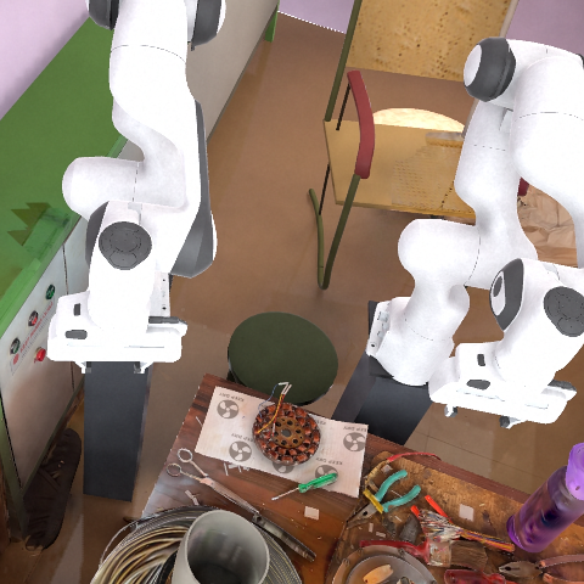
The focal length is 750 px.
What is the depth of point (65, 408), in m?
2.07
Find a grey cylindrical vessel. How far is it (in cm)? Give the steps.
Position in the image: (213, 543)
Endpoints: (179, 546), (267, 546)
Apparent size = 267 - 179 = 88 px
Actual size ≈ 11.4 cm
Depth = focal length · actual size / apparent size = 750 · 11.4 / 88 = 97.2 cm
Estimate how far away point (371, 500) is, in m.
1.39
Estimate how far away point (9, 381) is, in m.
1.58
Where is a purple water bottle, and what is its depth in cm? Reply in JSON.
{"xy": [543, 505], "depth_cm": 129.4}
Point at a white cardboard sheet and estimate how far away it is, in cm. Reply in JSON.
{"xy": [213, 439], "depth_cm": 143.6}
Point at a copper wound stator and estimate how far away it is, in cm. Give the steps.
Position in the image: (304, 447)
Endpoints: (255, 418), (317, 449)
Apparent size = √((317 - 255)² + (449 - 418)²) = 69 px
Actual size ≈ 13.2 cm
Depth = focal length · actual size / apparent size = 750 · 13.2 / 69 = 143.5 cm
